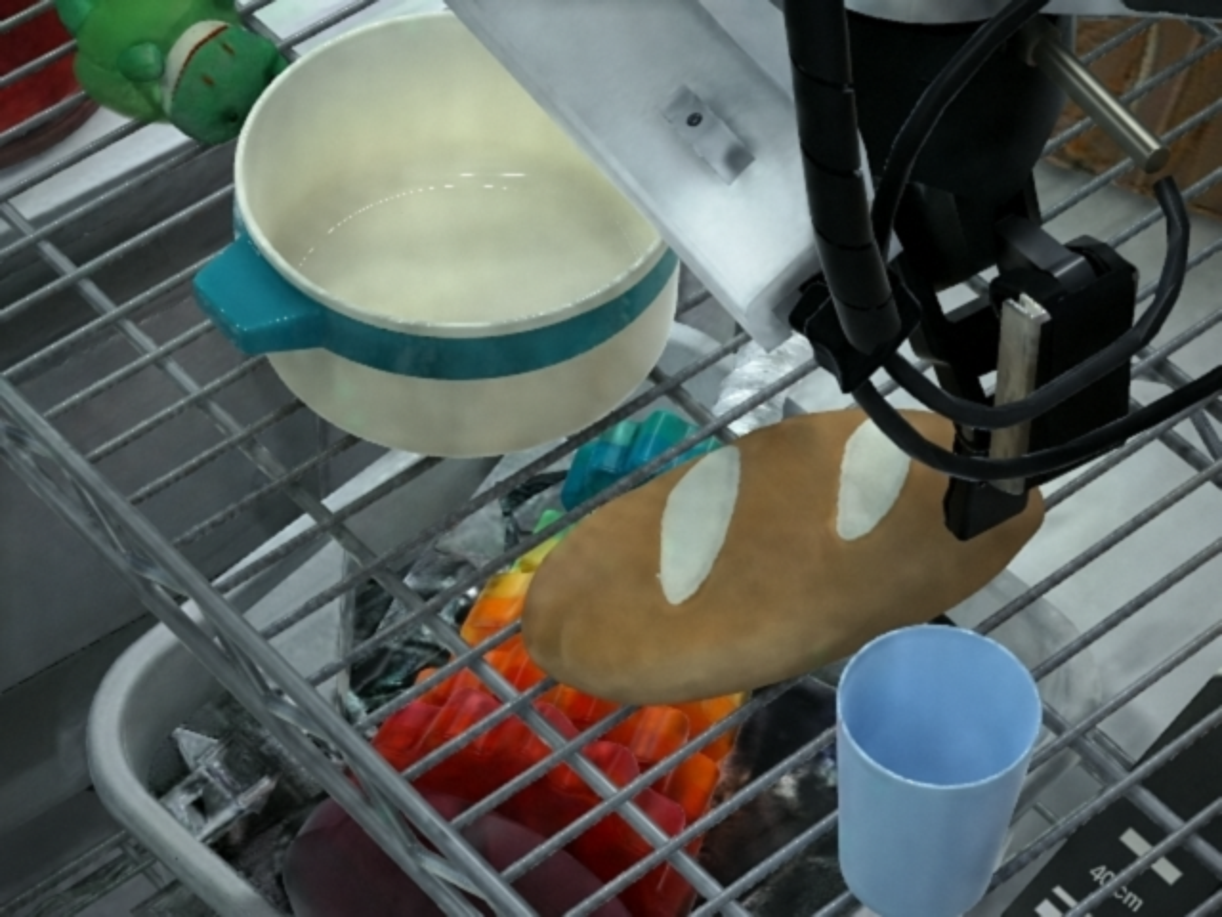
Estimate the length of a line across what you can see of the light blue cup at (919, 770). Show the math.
Actual size: about 4.5 cm
Opposite edges: (838, 770), (1026, 770)
Apparent size = 1026 - 838 = 188 px
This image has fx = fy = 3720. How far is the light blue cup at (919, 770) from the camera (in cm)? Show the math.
Distance from the camera = focal length * actual size / apparent size = 3720 * 4.5 / 188 = 89.0 cm
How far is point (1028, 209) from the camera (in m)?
0.849
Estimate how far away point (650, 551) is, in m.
0.934
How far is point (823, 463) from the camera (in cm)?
95.2
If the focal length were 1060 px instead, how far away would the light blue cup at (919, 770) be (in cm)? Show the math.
Distance from the camera = focal length * actual size / apparent size = 1060 * 4.5 / 188 = 25.4 cm
